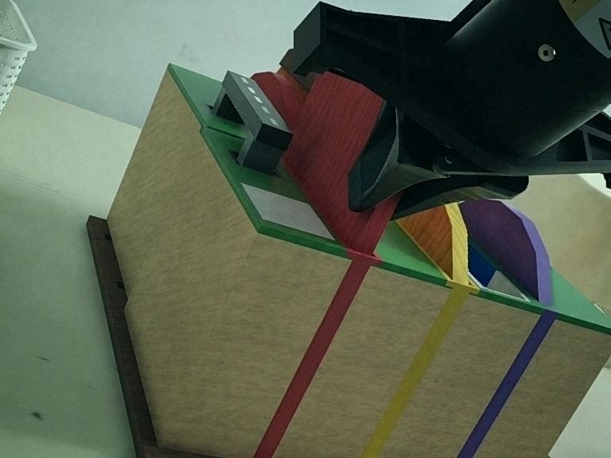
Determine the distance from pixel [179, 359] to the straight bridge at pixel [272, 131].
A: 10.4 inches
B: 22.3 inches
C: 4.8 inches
C
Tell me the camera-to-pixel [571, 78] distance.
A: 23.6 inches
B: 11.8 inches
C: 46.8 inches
B
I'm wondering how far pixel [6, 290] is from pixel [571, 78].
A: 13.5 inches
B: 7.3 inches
A
